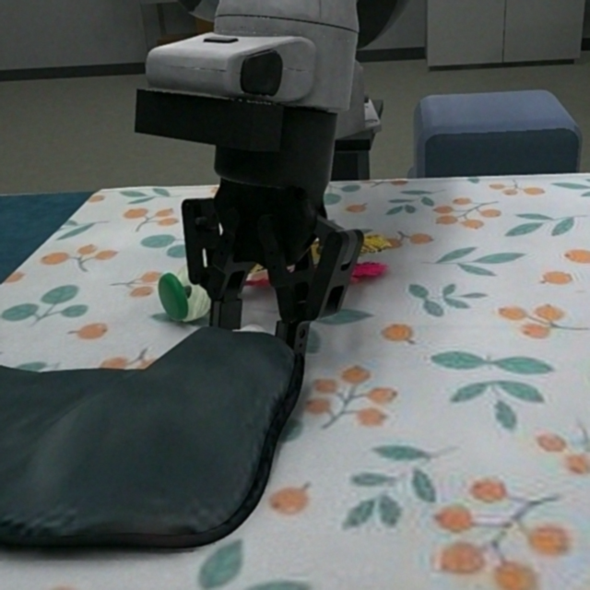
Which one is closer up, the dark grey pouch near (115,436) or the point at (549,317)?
The dark grey pouch near (115,436)
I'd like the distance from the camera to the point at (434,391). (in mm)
490 millimeters
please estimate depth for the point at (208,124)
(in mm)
422 millimeters
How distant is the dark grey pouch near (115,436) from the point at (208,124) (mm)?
174 millimeters
